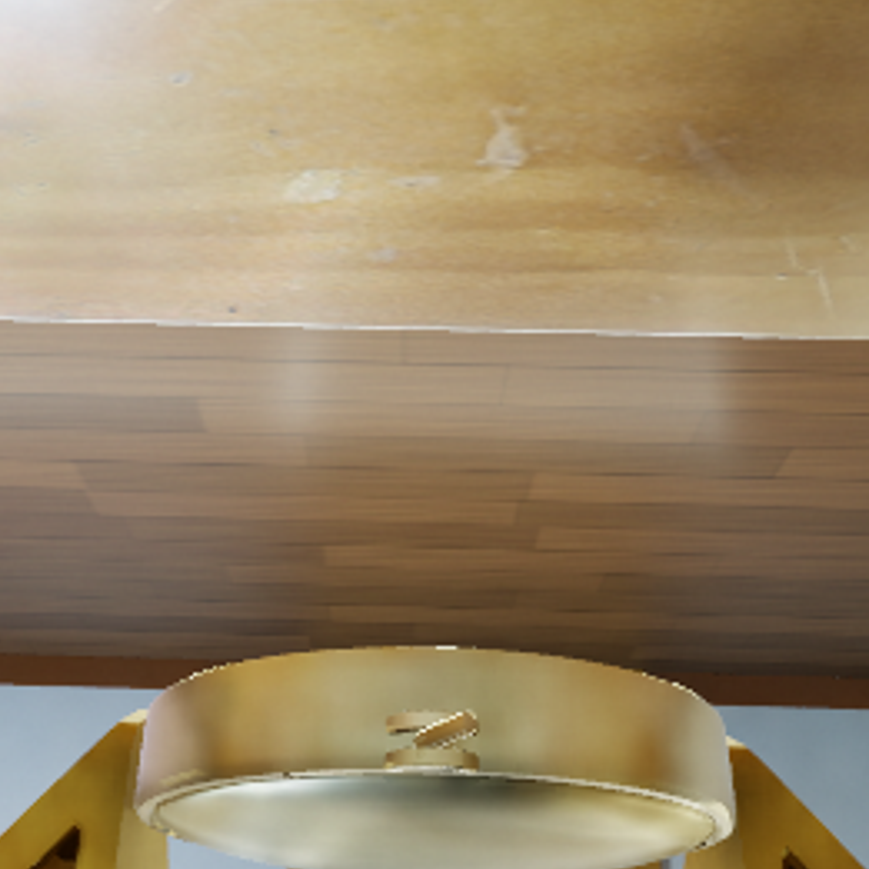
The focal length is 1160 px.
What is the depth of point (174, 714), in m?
0.10
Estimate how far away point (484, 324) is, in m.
0.22
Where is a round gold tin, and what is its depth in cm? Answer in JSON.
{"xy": [564, 764], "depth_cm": 8.7}
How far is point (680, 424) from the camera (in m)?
1.87
